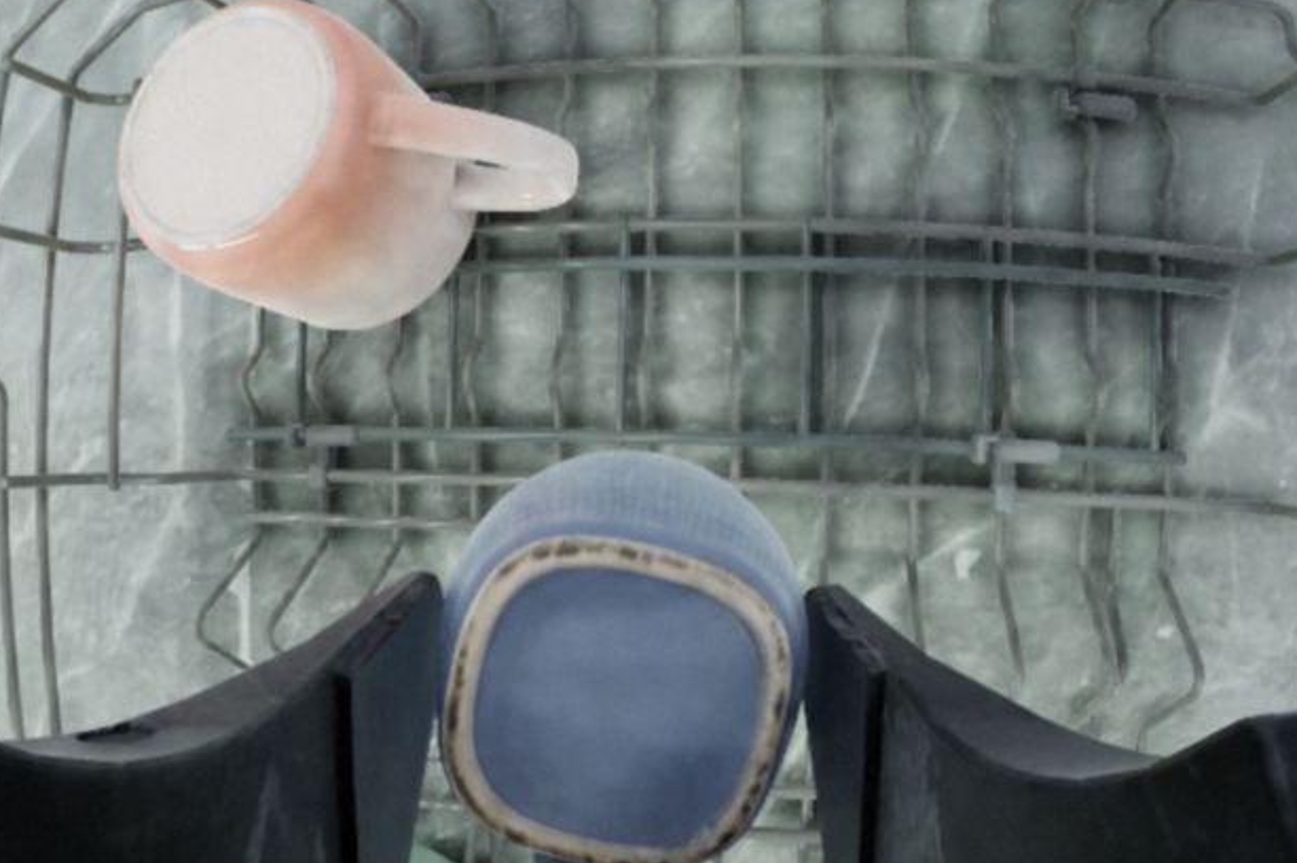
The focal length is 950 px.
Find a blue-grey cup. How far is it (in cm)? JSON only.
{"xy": [582, 641], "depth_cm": 11.6}
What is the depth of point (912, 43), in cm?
27.7
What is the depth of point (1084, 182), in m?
0.27
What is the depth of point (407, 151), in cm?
24.5
